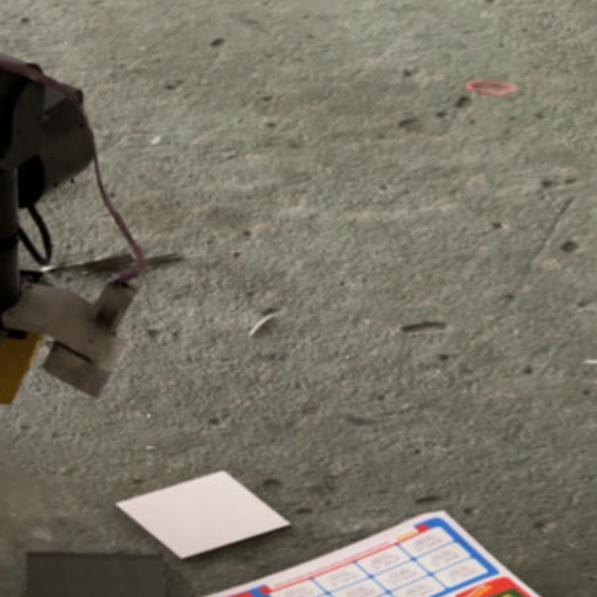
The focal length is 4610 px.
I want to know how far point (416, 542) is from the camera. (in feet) The depth is 10.3 ft.
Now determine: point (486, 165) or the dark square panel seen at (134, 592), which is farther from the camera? Point (486, 165) is further away.
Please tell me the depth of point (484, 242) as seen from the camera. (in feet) The depth is 11.6 ft.
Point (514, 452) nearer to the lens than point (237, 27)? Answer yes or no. yes
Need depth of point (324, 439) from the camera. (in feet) 10.7 ft or so.
